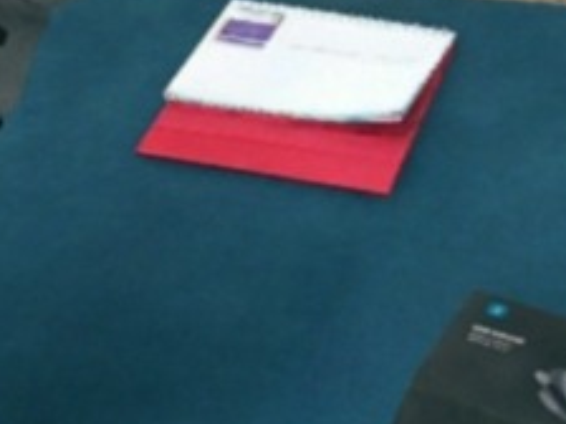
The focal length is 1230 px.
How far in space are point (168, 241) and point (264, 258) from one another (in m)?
0.08

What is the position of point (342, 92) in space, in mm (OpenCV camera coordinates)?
(49, -98, 1012)

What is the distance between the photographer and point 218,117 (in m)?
1.02

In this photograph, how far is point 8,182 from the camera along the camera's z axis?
1.00m

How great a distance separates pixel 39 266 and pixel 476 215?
1.068ft

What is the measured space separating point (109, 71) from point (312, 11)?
0.19 m

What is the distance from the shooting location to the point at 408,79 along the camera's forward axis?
1007 mm

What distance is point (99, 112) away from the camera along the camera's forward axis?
1056 millimetres

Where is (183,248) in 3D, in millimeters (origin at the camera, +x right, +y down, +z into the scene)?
(-73, 27, 925)

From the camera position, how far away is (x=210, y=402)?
815 mm

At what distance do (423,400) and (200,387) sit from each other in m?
0.21

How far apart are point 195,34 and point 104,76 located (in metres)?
0.09

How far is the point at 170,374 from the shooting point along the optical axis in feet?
2.75

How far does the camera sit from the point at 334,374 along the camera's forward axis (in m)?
0.82

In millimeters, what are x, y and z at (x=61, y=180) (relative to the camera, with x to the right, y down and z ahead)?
(-174, -25, 997)

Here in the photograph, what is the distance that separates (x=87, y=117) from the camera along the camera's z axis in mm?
1053

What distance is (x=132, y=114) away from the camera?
1049 mm

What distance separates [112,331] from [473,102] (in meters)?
0.35
